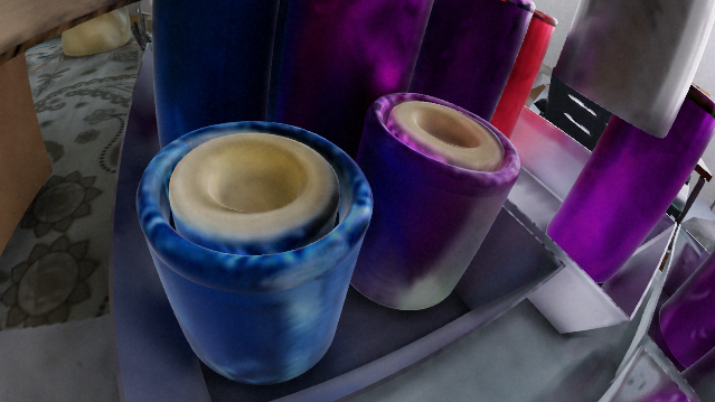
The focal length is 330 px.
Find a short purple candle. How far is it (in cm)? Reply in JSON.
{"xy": [433, 183], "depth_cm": 8.0}
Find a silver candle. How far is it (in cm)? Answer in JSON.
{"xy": [660, 46], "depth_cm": 6.6}
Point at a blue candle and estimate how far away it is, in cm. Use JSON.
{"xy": [219, 9], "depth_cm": 8.8}
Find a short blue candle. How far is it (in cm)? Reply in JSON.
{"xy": [265, 250], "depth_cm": 5.4}
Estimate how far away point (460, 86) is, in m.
0.15
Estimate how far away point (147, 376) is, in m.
0.05
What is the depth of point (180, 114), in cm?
10.6
